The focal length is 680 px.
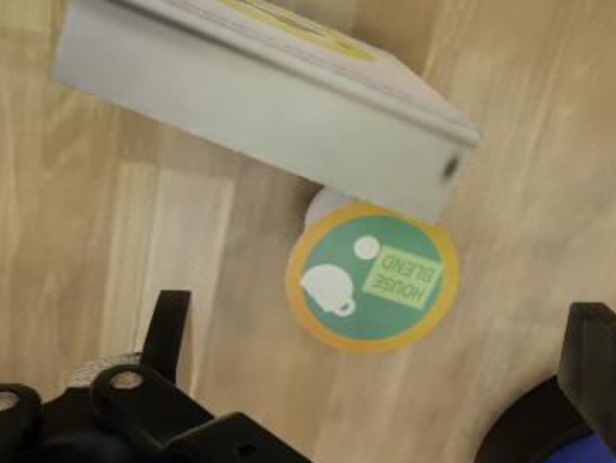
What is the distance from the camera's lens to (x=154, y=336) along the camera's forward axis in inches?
5.03

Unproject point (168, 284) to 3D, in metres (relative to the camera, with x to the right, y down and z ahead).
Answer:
(-0.053, 0.020, 0.252)

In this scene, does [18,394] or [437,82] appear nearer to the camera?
[18,394]

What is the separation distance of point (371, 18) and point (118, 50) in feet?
0.379

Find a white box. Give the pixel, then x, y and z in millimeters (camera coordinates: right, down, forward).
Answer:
(271, 54), at (-7, -33, 126)

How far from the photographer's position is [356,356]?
0.270 metres

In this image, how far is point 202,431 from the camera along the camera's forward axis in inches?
3.52

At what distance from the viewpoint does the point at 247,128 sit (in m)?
0.131

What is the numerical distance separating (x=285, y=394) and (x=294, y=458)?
7.65 inches

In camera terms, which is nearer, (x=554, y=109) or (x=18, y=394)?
(x=18, y=394)

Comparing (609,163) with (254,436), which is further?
(609,163)

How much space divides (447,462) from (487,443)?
0.070ft

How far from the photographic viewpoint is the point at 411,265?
0.204 m

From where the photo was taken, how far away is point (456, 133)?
13.5 cm

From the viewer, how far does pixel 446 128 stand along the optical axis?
134 mm

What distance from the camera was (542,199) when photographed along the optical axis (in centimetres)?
24.8

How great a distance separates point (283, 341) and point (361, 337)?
0.059m

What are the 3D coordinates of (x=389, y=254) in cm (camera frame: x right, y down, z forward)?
(2.3, 0.7, 20.2)
